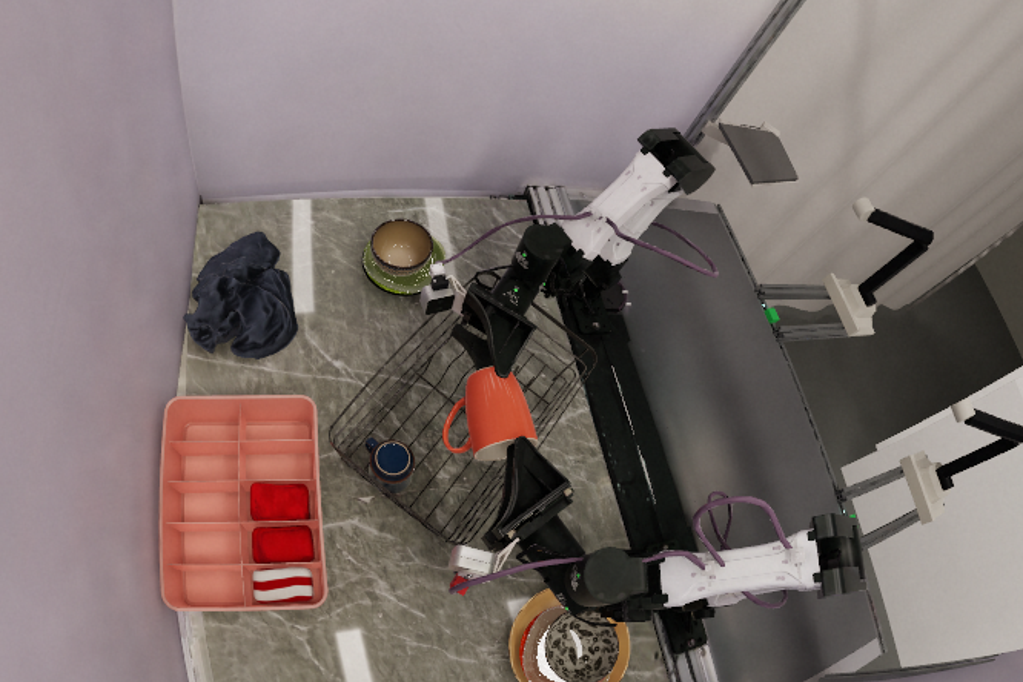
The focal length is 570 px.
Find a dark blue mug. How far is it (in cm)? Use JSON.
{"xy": [395, 456], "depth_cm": 76.9}
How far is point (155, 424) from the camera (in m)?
0.663
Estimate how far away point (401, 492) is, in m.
0.847
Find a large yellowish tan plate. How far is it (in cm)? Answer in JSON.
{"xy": [618, 672], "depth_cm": 81.2}
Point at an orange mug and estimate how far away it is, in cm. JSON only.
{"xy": [487, 418], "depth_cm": 67.6}
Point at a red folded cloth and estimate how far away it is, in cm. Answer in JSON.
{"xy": [301, 539], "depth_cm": 70.7}
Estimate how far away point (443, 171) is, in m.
1.148
